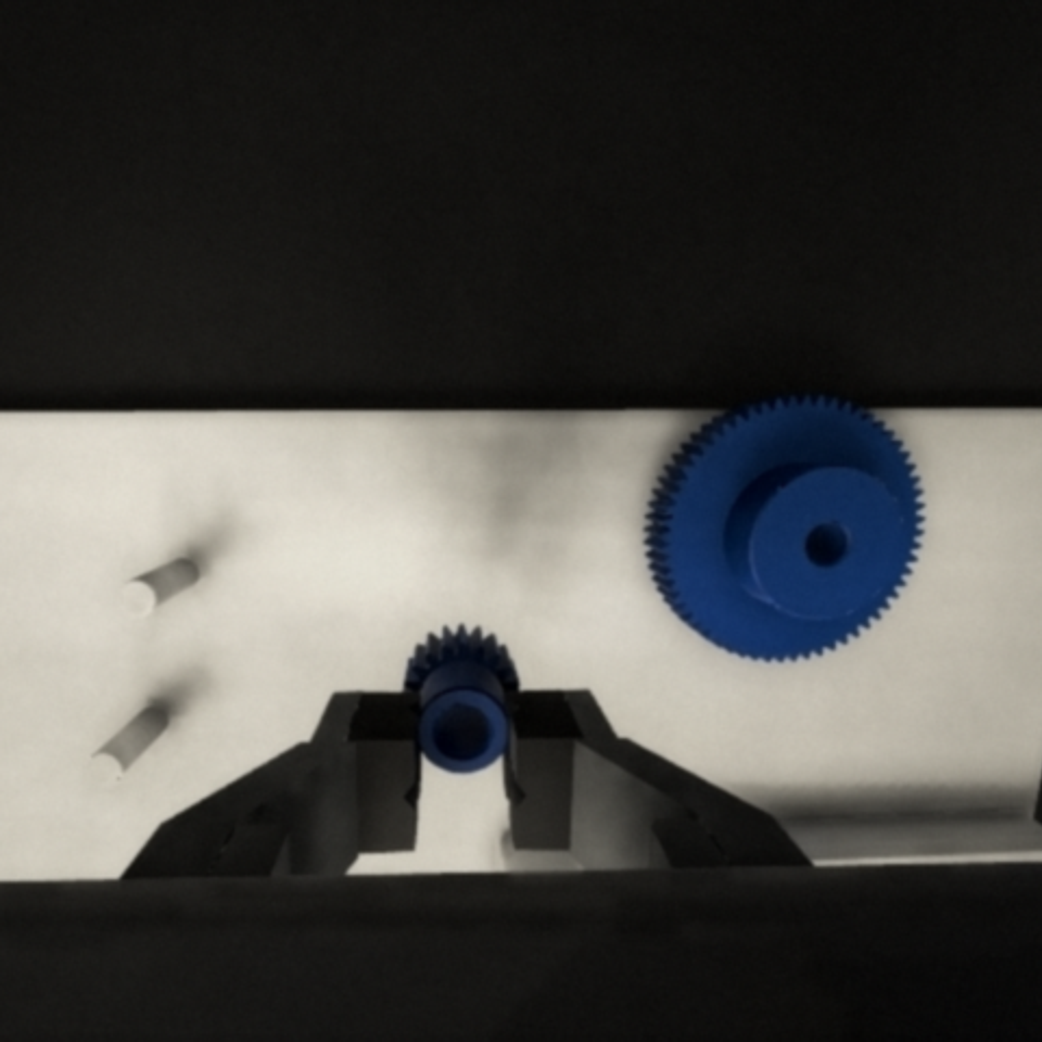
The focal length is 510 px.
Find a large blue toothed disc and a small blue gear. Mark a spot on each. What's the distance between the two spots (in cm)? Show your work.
Large blue toothed disc: pixel (750, 543), depth ~ 10.7 cm
Small blue gear: pixel (459, 721), depth ~ 9.5 cm
Difference across the image ~ 6.9 cm
Depth difference = 10.7 - 9.5 = 1.2 cm
Distance = sqrt(difference across the image**2 + depth difference**2) = sqrt(6.9**2 + 1.2**2) = 7.0 cm
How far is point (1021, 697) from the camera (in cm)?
13.8
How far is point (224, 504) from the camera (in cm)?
12.0
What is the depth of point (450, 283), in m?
0.121
